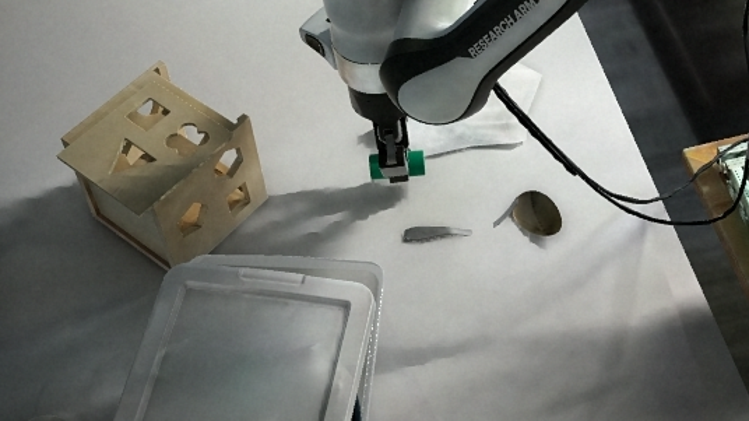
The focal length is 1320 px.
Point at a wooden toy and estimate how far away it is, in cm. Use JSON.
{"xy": [97, 153], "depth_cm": 136.2}
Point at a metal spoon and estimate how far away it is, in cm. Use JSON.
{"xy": [527, 206], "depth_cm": 146.8}
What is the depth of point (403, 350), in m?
1.36
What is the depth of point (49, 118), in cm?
159.1
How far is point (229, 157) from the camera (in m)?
1.54
